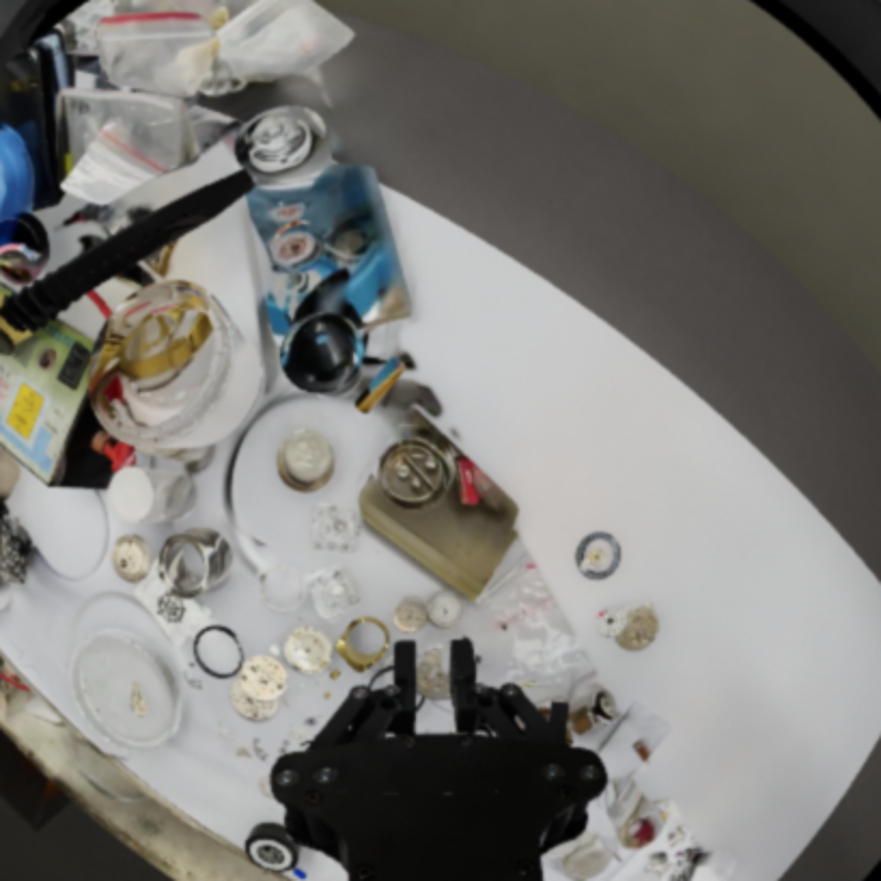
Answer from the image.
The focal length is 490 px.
alignment move for the translucent round dish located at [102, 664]? Answer in centimeters. Roughly is fine.
=> left 19 centimetres / down 6 centimetres
Quick one: depth of the translucent round dish? Answer in centimeters. Roughly is fine.
=> 23 centimetres
